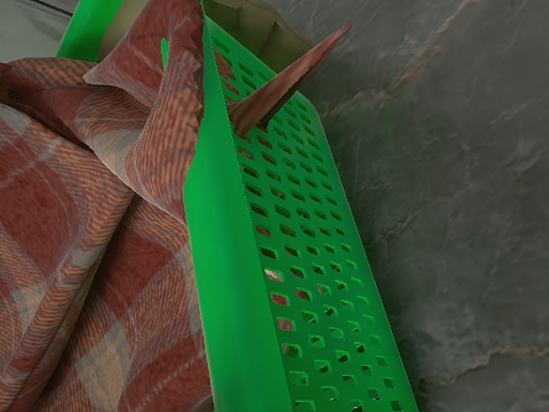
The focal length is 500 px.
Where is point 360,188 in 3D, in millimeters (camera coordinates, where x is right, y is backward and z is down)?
(37, -216, -7)

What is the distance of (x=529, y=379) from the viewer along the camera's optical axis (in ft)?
0.47

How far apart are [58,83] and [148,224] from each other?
6.4 centimetres

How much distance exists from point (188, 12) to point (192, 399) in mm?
142

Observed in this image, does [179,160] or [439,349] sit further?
[439,349]

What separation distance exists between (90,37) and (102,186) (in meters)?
0.09

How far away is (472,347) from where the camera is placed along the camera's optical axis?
161mm

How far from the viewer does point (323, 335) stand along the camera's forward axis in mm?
143

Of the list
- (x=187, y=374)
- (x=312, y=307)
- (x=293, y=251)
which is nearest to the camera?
(x=312, y=307)

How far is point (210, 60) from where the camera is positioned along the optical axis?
14.2cm

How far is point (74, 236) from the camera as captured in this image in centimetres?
20.3

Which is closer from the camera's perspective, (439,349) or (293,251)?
(439,349)

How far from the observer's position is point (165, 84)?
0.439 feet

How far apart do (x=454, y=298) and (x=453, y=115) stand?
67 millimetres

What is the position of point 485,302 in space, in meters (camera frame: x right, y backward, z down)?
(0.070, -0.160, 0.032)

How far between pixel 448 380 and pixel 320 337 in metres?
0.06

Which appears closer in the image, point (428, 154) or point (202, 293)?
point (202, 293)

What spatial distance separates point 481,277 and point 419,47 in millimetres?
97

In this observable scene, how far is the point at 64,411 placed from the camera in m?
0.25

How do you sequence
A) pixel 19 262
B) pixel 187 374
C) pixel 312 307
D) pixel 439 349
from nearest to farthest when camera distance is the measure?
pixel 312 307, pixel 439 349, pixel 187 374, pixel 19 262

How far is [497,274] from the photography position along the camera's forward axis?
0.520 feet

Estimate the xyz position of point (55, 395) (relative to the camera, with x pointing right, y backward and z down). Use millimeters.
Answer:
(-109, -261, 95)

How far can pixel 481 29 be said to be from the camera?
18.0 centimetres
